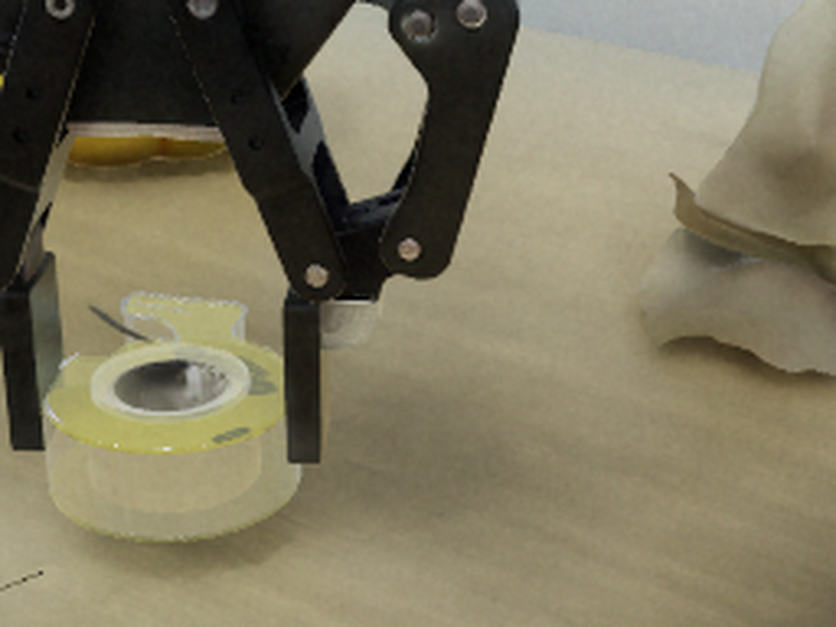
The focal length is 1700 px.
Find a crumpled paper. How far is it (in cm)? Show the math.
Location: (769, 217)
Opposite edges: (749, 349), (778, 26)
Size in pixels = sqrt((778 - 749)**2 + (349 - 26)**2) = 324 px
Physical size ~ 8.8 cm
Depth = focal length * physical size / size in pixels = 1700 * 8.8 / 324 = 46.2 cm
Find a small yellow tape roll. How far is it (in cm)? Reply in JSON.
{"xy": [177, 478], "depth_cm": 33.7}
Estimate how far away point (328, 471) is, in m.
0.398
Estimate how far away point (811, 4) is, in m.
0.457
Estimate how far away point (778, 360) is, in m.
0.446
